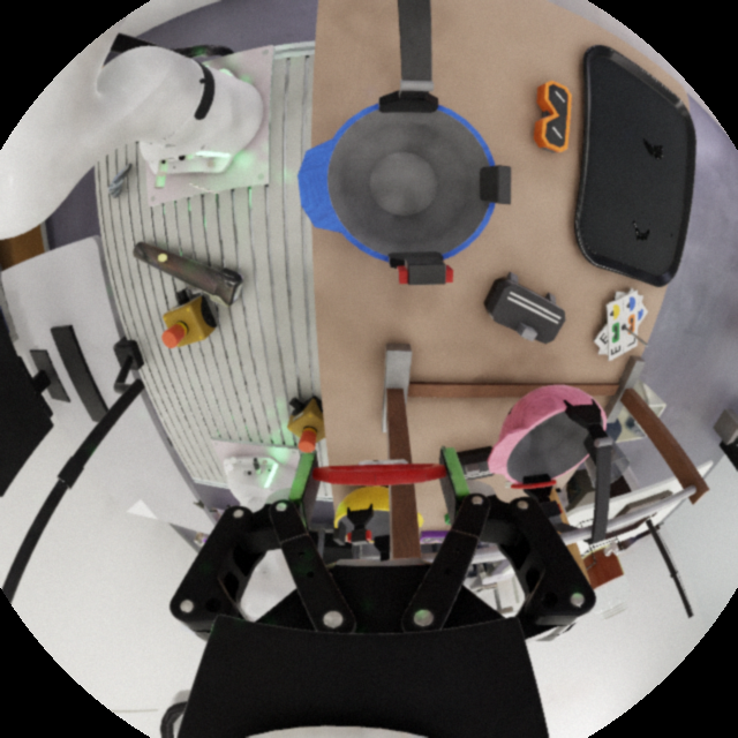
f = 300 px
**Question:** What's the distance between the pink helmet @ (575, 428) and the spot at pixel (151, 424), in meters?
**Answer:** Around 1.012 metres.

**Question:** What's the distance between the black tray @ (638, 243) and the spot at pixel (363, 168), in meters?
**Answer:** Around 0.413 metres.

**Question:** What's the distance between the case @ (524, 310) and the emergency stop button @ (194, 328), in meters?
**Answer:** Around 0.520 metres.

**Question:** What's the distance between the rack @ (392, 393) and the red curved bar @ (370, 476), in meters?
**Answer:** Around 0.285 metres.

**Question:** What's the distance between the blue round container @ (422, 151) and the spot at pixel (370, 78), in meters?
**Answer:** Around 0.111 metres.

